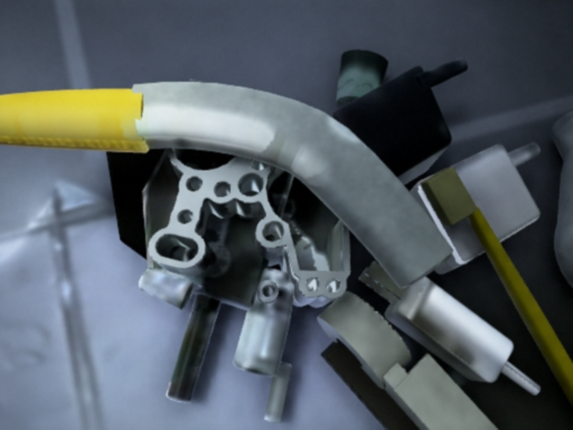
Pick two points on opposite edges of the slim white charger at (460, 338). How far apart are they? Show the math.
Real size ≈ 8.1 cm
Opposite edges: (365, 267), (535, 394)
Size in the image = sqrt((535 - 365)^2 + (394 - 267)^2) = 212 px
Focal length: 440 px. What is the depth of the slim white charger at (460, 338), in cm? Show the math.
Distance = focal length * real size / size in the image = 440 * 8.1 / 212 = 16.8 cm
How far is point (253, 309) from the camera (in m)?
0.15
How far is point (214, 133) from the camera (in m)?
0.14
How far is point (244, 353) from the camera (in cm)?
14.8
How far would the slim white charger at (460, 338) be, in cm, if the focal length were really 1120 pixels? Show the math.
Distance = focal length * real size / size in the image = 1120 * 8.1 / 212 = 42.8 cm
